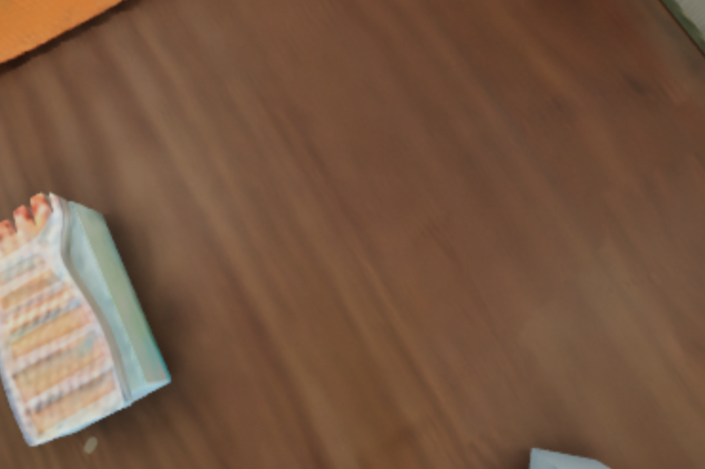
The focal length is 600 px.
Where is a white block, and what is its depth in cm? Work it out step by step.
Location: (73, 348)
Edge pixels: (14, 210), (101, 417)
Size in the image = sqrt((101 - 14)^2 + (417 - 210)^2) = 225 px
True size: about 7.2 cm
Distance = focal length * true size / size in the image = 600 * 7.2 / 225 = 19.2 cm
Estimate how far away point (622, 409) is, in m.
0.20
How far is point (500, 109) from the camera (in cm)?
22.4
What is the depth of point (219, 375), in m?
0.21
